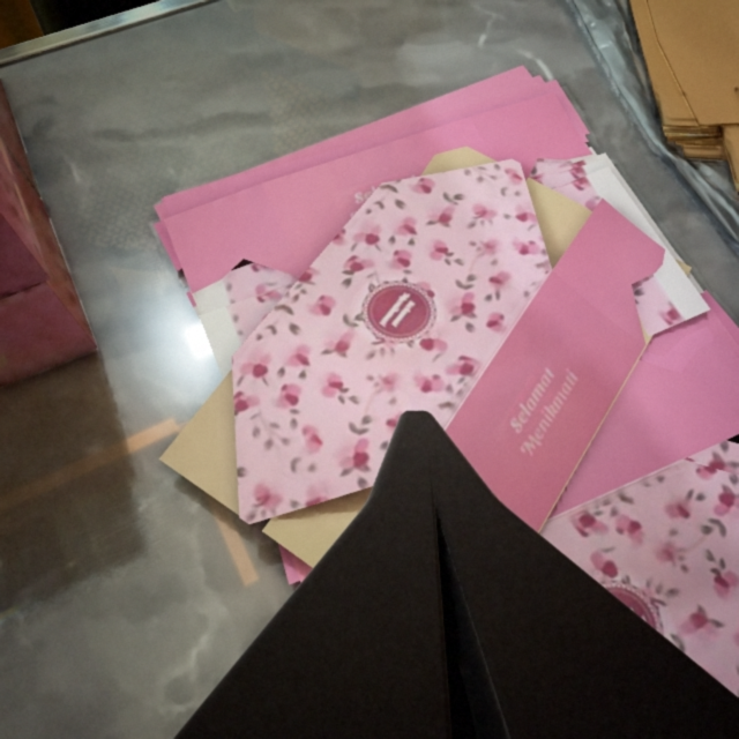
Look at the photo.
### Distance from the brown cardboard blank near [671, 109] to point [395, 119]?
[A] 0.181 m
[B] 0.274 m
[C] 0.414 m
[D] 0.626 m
[A] 0.181 m

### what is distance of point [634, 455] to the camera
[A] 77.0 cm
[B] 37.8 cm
[B] 37.8 cm

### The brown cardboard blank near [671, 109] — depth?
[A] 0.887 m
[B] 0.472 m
[B] 0.472 m

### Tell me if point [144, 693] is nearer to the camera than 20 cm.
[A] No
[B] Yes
[A] No

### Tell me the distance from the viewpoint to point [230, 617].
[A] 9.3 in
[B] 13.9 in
[B] 13.9 in

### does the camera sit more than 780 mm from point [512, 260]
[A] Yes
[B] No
[B] No

